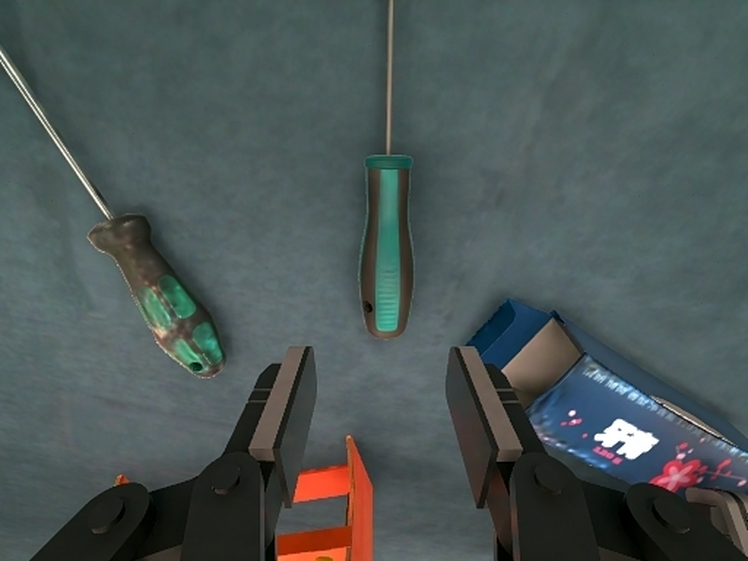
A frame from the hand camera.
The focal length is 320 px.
Query: Where does the green handled screwdriver located at (180, 308) sit, left or right, with respect to the gripper?
Result: Horizontally, the green handled screwdriver located at (180, 308) is offset from the gripper to the left.
Query: in my own camera frame should I move up or down so I'm pointing straight at the teal handled screwdriver located at (382, 234)
Result: Pointing the TCP at the teal handled screwdriver located at (382, 234) means moving it in the image up.
Query: You're looking through the wrist camera. How would you move to aim straight at the spot at pixel (379, 234)? No need to be exact.
Result: The sideways and vertical offset from the gripper's axis to the spot at pixel (379, 234) is 0 centimetres left and 3 centimetres up.
Query: Gripper-to-spot at pixel (379, 173) alignment offset, please. No need to be exact.
Result: Aiming the tool tip at the spot at pixel (379, 173) without moving forward requires 0 centimetres left and 5 centimetres up.
Query: In which lateral direction, left or right, does the spot at pixel (662, 475) sit relative to the gripper?
Result: From the hand's current position, the spot at pixel (662, 475) is to the right.
Query: In the approach direction, what's the distance between the fingertips and the teal handled screwdriver located at (382, 234)? No need to be exact.
Result: The teal handled screwdriver located at (382, 234) lies ahead of the gripper tips, along the gripper axis, by 5 centimetres.
Query: Robot self-check: advance 3 centimetres in gripper direction; still short of the green handled screwdriver located at (180, 308)?
Result: yes
